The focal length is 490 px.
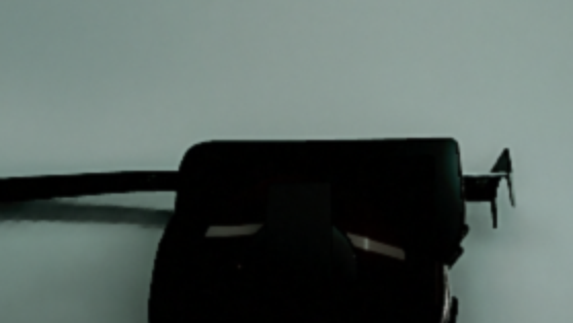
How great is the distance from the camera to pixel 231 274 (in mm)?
132

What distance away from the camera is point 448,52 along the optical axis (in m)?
0.202

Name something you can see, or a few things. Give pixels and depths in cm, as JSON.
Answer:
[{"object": "tape measure", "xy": [352, 319], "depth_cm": 12.2}]

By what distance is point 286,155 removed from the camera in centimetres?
14.4

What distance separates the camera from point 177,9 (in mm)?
229

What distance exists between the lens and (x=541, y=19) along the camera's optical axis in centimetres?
20.2

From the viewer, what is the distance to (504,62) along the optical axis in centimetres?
19.6

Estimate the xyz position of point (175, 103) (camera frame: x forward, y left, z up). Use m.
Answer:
(0.209, 0.043, 0.022)

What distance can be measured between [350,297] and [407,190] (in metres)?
0.035

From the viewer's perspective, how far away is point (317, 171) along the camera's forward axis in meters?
0.142

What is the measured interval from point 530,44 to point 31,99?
208mm

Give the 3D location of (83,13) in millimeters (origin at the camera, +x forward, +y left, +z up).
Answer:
(235, 85, 62)

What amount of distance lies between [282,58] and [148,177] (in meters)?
0.078

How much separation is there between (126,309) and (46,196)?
49mm

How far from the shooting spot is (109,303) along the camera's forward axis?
0.177m
